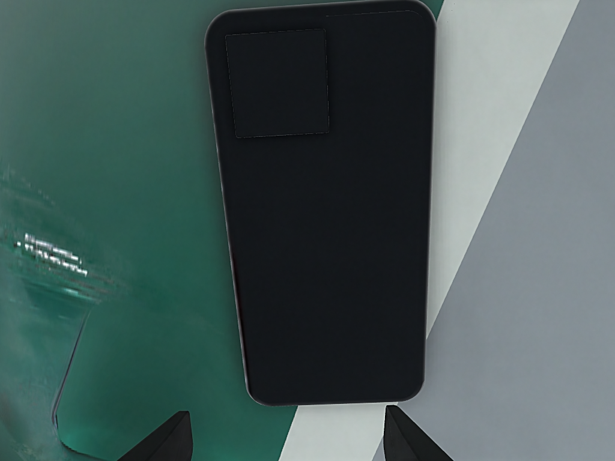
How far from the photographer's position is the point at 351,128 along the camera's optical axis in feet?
0.45

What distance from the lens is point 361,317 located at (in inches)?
6.25

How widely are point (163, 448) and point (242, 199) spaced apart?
8.6 cm

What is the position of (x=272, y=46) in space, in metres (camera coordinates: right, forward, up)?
(-0.012, 0.128, 0.062)

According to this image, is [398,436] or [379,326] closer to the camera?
[398,436]

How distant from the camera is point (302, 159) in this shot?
14.0 centimetres

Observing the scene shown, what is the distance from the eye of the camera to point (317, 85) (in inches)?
5.16

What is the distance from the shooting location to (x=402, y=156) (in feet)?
0.46

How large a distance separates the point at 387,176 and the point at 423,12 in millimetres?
56

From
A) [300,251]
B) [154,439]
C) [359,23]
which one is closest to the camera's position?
[154,439]

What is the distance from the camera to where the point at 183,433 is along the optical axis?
0.329 feet

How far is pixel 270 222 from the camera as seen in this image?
0.15 m

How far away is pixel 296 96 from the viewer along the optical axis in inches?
5.21

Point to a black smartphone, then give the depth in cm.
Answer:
(334, 90), 13.3 cm

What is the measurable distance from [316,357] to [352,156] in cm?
8.7

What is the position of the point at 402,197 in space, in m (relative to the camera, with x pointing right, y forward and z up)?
(0.036, 0.144, 0.013)

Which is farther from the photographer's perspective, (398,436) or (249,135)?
(249,135)

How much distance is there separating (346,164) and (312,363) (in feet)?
0.29
